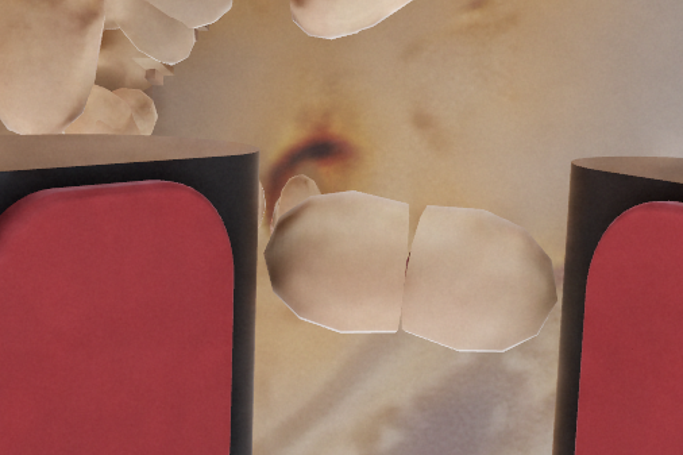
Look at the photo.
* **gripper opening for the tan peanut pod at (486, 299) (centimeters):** 1.5
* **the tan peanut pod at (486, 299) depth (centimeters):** 14.8
